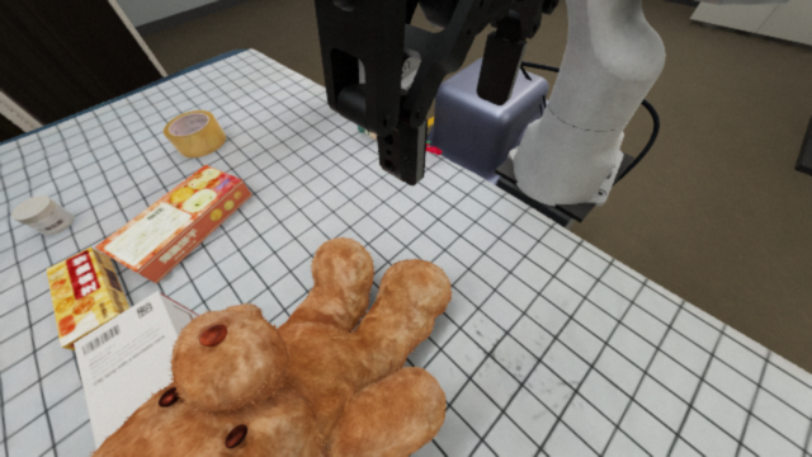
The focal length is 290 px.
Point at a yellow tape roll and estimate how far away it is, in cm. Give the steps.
Pixel: (183, 132)
Opposite edges: (175, 147), (216, 119)
Size in pixels = sqrt((216 - 175)^2 + (147 - 119)^2) = 50 px
True size ≈ 9.8 cm
Distance from the camera = focal length * true size / size in pixels = 290 * 9.8 / 50 = 56.8 cm
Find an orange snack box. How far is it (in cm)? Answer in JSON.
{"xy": [174, 232], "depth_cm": 44.6}
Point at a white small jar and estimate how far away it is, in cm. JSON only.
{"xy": [48, 224], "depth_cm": 49.2}
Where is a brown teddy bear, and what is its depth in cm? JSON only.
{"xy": [284, 392], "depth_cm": 20.8}
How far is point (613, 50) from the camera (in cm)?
32.5
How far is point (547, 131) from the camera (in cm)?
43.8
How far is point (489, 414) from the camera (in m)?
0.332
